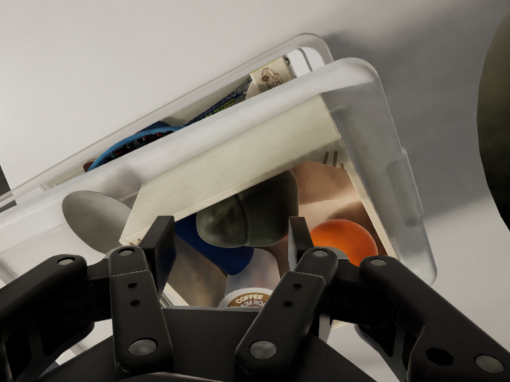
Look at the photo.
> Give the horizontal offset in the image from the fingertips to the spot at <103, 243>. No need to be exact.
Maybe 10 cm left.
> How far from the camera would you say the spot at <103, 243> is? No need to be exact.
It's 29 cm away.
> Which way to the spot at <324, 199> from the tool tip, left or right?
Right, that's it.
